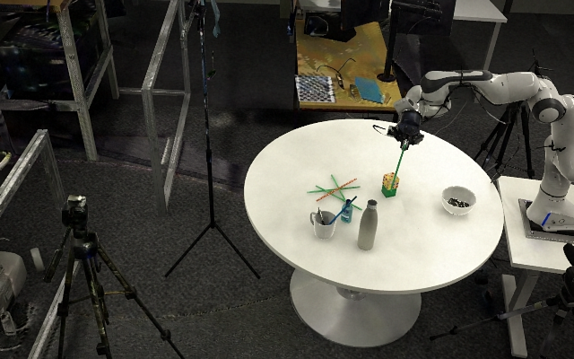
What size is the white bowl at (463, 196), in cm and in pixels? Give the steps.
Real size: about 16.2 cm
Opposite edges: (441, 200), (476, 200)
Size in the image = 476 - 441 = 35 px
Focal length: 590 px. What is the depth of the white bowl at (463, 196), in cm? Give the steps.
Depth = focal length * real size / size in the image = 590 * 16.2 / 35 = 273.1 cm
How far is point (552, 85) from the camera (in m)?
2.235
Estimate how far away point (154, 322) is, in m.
2.410
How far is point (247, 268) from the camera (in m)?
3.352
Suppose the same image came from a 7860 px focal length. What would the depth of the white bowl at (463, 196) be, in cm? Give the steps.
Depth = focal length * real size / size in the image = 7860 * 16.2 / 35 = 3638.1 cm
